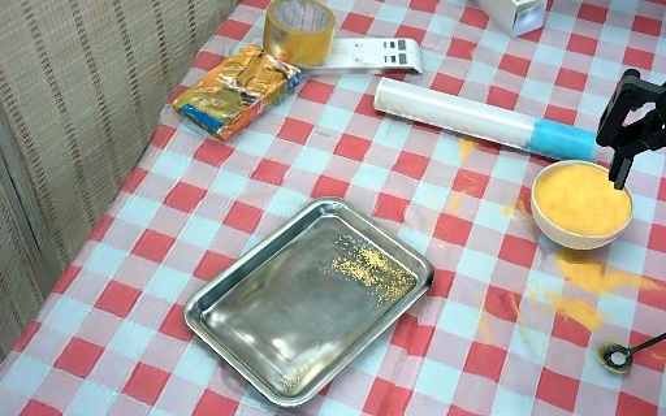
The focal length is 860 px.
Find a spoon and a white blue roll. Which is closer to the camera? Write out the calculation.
Spoon: at (606, 359), depth: about 91.8 cm
White blue roll: at (467, 122), depth: about 110.1 cm
Depths: 91.8 < 110.1
Closer: spoon
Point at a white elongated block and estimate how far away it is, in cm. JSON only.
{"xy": [388, 63], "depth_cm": 119.2}
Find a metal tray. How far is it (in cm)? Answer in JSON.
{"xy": [315, 252], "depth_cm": 100.2}
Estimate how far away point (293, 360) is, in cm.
91.1
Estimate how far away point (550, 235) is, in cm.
98.8
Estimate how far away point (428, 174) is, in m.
1.09
